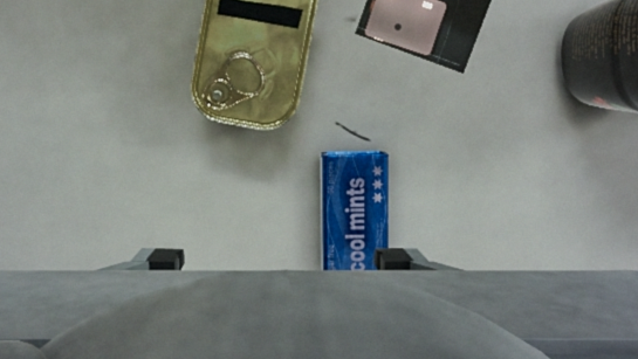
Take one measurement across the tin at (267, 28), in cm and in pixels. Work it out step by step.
Physical size ≈ 5.6 cm
Opposite edges: (201, 16), (311, 37)
Size in the image = √((311 - 201)² + (37 - 16)²) = 112 px
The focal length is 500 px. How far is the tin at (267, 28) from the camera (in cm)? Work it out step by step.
Distance = focal length × physical size / size in the image = 500 × 5.6 / 112 = 25.0 cm
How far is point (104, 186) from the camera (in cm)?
30.4
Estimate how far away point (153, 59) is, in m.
0.30
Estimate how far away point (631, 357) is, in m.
0.09
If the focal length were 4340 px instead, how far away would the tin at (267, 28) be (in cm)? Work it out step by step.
Distance = focal length × physical size / size in the image = 4340 × 5.6 / 112 = 217.0 cm
